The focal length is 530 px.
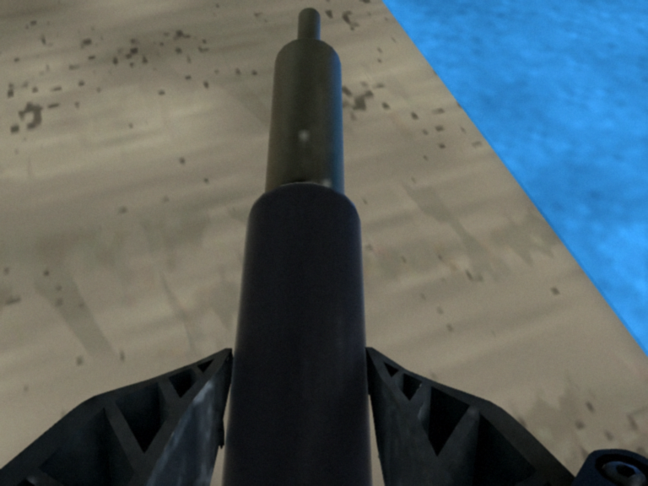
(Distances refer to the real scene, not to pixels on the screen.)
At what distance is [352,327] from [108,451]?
2.09 inches

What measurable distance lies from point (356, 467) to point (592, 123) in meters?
0.176

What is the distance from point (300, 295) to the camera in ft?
0.371

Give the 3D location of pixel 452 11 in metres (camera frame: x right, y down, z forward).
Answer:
(0.060, -0.109, 0.250)

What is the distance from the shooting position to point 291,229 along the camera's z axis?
0.122 metres

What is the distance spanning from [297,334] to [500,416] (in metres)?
0.044

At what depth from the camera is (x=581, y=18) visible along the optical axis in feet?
0.819

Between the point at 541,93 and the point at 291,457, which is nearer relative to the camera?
the point at 291,457

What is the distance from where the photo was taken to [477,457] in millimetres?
82

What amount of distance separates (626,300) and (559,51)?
123mm

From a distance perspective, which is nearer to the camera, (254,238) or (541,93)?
(254,238)

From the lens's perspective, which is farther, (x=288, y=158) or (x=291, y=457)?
(x=288, y=158)

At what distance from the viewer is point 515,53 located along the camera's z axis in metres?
0.235

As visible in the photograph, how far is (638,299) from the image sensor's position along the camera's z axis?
170 millimetres

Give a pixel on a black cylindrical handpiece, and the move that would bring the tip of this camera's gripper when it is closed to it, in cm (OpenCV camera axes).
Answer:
(316,235), offset (0.4, -3.4, -0.1)

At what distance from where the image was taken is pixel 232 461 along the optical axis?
0.101 m

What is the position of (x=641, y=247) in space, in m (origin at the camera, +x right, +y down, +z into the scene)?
(0.108, 0.002, 0.181)

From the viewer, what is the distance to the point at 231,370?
11.7 centimetres
